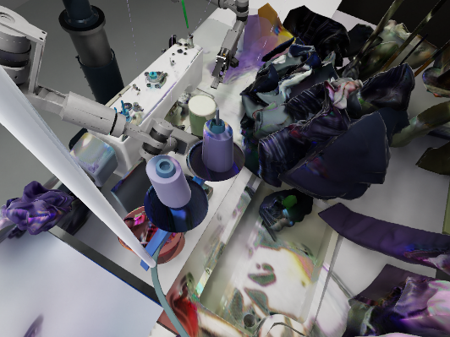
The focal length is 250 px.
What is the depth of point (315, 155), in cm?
68.8
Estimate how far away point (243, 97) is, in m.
0.919
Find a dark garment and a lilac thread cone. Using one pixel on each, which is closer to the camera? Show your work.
Dark garment: at (370, 122), depth ≈ 62.9 cm
Lilac thread cone: at (212, 159), depth ≈ 54.2 cm
Compare the depths: 54.2 < 62.9
Answer: lilac thread cone
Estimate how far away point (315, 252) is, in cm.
93.8
